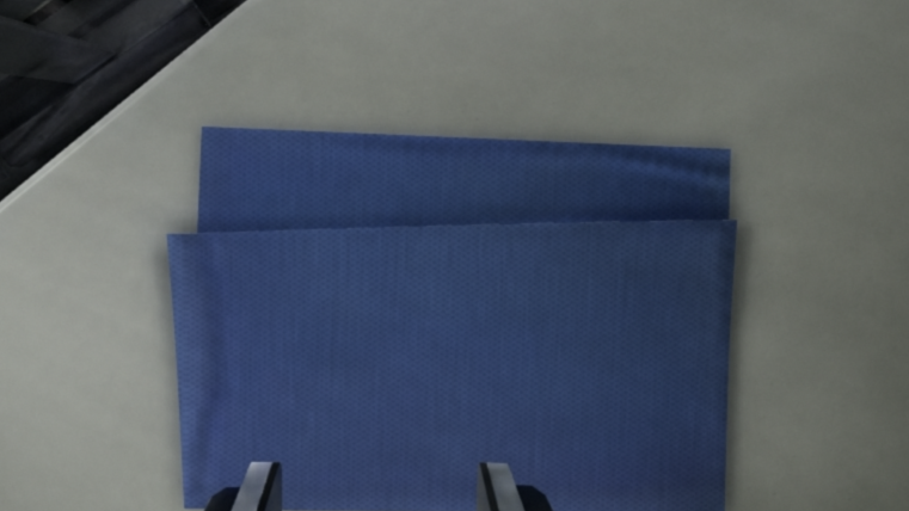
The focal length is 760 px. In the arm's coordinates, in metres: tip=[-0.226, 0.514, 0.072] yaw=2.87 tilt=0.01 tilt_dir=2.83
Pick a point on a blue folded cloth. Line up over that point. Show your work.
Blue folded cloth: at (321, 368)
Going straight down, the gripper lands at: (381, 362)
Offset right in the picture ≈ -0.021 m
Offset up in the picture ≈ -0.002 m
Picture right, in the arm's axes = (cos(yaw), sin(yaw)) = (cos(2.87), sin(2.87)) = (-0.963, 0.268)
Picture up, in the arm's axes = (-sin(yaw), cos(yaw)) = (-0.268, -0.963)
Move = offset right · picture right + offset up · picture up = -0.021 · (-0.963, 0.268) + (-0.002) · (-0.268, -0.963) = (0.021, -0.004) m
Target = tip + move = (-0.226, 0.514) + (0.021, -0.004) = (-0.205, 0.510) m
Distance to move = √(0.021² + (-0.004)²) = 0.021 m
Lined up before the move (within 0.02 m)? 0.021 ≥ 0.02, so no
